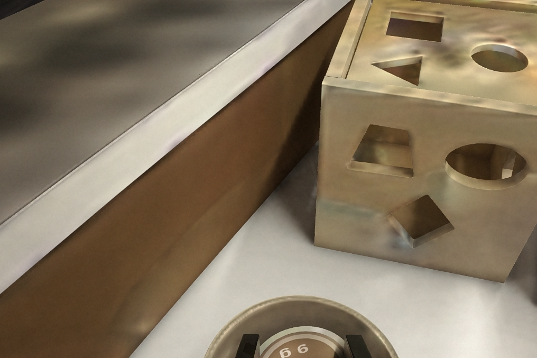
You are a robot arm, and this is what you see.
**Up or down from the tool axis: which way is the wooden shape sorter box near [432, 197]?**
up

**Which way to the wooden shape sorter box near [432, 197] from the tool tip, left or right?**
right

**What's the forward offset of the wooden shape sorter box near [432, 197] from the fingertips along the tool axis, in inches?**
4.2 in

